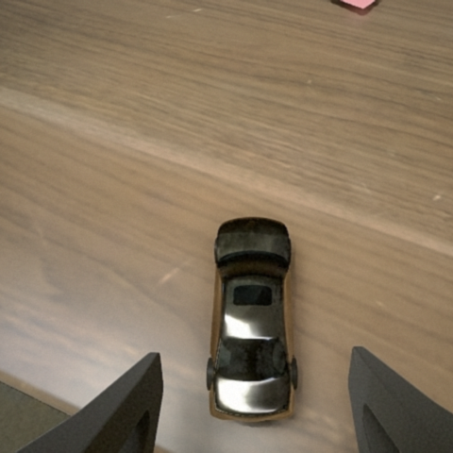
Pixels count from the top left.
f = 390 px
width of the black toy car at (246, 312)? Round it.
3 cm
What's the camera depth reading for the black toy car at (246, 312)? Round it.
13 cm
Please estimate the real-world length of the black toy car at (246, 312), taking its longest visible dimension. Round it.
7 cm
